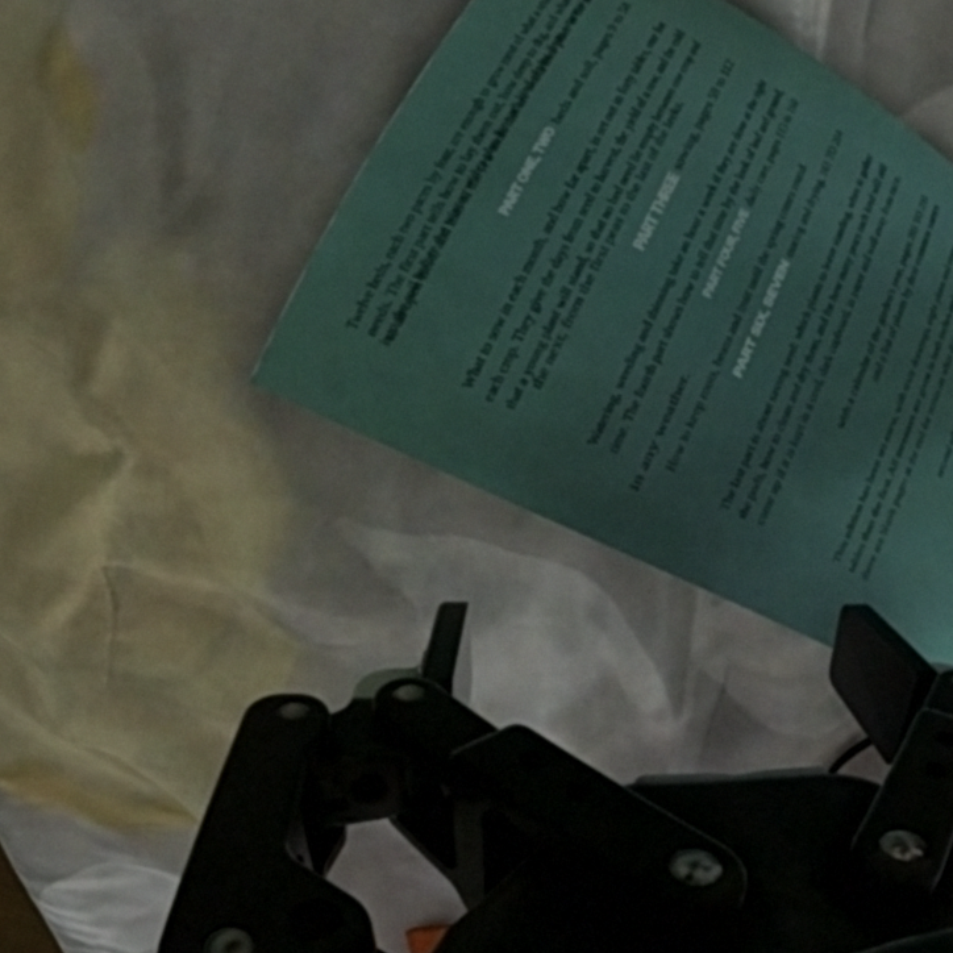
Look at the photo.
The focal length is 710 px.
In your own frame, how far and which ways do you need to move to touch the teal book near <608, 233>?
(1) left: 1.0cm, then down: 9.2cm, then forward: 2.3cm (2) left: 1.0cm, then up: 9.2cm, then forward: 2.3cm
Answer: 2
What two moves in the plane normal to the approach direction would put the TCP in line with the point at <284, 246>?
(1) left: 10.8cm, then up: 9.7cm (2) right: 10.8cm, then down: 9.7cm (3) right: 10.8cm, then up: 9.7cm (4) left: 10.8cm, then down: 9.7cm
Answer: 1
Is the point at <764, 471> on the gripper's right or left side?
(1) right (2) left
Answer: 1
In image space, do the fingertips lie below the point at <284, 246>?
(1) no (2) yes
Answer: 2
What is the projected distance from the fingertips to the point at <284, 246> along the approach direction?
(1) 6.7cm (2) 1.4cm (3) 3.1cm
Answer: 1
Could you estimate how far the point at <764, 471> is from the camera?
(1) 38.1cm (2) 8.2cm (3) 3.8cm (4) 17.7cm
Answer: 4
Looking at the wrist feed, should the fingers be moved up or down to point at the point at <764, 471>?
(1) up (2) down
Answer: 1
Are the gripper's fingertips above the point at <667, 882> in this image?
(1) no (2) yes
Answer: 2
